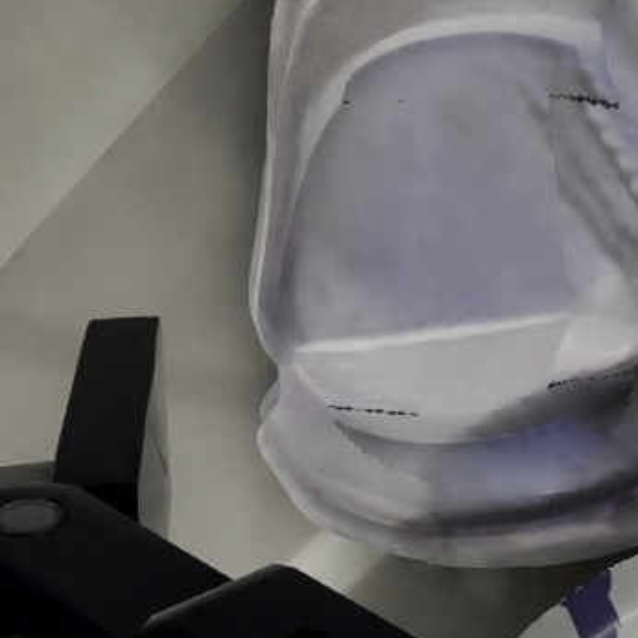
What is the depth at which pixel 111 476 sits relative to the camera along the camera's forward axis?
124 mm

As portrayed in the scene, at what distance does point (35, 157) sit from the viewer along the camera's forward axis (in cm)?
21.2

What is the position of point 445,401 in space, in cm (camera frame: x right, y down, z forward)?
(1.7, 1.1, 22.0)

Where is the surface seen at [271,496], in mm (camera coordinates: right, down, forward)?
(-7, 26, 234)

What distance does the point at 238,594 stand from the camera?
0.10 meters

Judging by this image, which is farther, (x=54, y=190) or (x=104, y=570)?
(x=54, y=190)

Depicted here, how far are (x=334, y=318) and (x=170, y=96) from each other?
36mm

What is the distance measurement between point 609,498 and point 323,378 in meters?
0.05

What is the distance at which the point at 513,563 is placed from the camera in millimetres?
225

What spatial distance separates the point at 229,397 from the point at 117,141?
40mm

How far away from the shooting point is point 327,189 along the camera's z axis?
205mm

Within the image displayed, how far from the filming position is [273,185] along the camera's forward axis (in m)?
0.20

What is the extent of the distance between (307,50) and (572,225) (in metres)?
0.04

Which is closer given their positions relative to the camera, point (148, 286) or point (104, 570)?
point (104, 570)

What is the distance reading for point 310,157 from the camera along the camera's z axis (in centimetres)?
20.6

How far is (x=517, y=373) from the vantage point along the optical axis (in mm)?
216

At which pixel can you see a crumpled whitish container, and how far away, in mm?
(371,240), 203 mm
